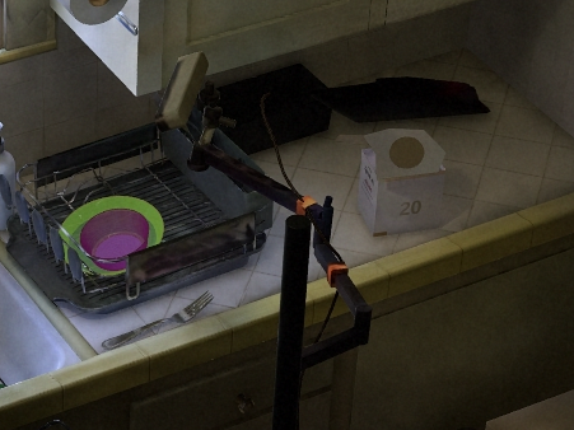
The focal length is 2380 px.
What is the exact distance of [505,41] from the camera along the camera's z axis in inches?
182.23

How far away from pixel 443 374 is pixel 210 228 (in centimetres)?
61.8

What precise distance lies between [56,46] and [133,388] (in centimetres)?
65.4

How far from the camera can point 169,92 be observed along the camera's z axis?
11.575 ft

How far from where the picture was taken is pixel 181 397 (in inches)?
157.59

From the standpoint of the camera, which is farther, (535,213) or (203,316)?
(535,213)

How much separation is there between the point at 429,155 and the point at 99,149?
58.3 cm

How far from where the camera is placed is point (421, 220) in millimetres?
4234

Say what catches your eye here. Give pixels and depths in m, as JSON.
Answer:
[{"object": "drying rack", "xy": [208, 229], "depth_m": 4.009}, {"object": "drawer", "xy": [228, 397], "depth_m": 4.069}]

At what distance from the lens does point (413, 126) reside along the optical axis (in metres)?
4.520

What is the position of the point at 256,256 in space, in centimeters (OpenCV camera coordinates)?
(-5.3, 7.2, 416.1)

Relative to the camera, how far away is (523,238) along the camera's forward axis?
168.27 inches

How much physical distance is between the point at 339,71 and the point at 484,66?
1.003ft

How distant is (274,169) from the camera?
14.367 ft

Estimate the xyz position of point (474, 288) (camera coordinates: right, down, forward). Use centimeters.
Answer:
(33.7, 13.2, 428.8)

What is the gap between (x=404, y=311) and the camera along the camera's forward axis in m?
4.215

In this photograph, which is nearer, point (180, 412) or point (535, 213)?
point (180, 412)
